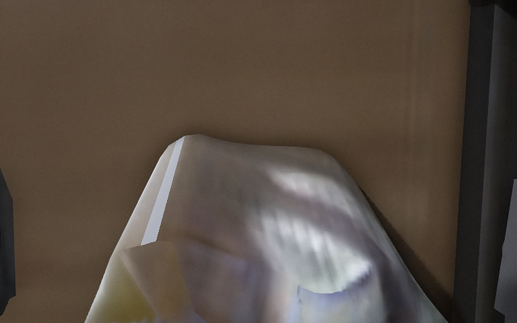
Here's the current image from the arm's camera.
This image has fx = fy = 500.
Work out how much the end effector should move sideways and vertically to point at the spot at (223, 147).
Left by 0.8 centimetres / up by 0.8 centimetres.
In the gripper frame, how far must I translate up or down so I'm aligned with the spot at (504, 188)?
Up by 0.1 centimetres.
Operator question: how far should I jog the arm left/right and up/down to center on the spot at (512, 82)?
Right by 4.9 centimetres / up by 2.3 centimetres.
